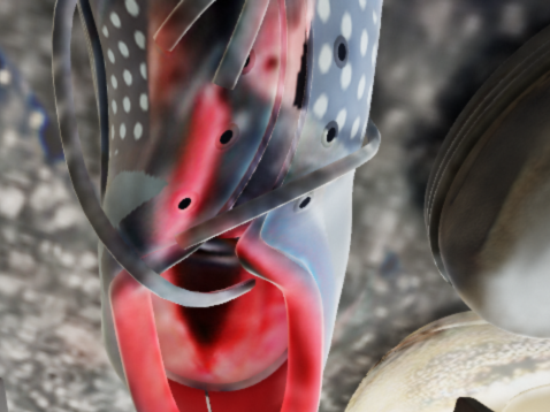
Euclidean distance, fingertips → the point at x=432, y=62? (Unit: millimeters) Roughly 126 millimeters.
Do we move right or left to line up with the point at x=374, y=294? Right.
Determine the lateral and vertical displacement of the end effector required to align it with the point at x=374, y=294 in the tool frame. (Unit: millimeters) 55 millimeters to the right; 36 millimeters down.
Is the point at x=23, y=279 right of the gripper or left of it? Left.
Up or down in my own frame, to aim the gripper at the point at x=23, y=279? Down.
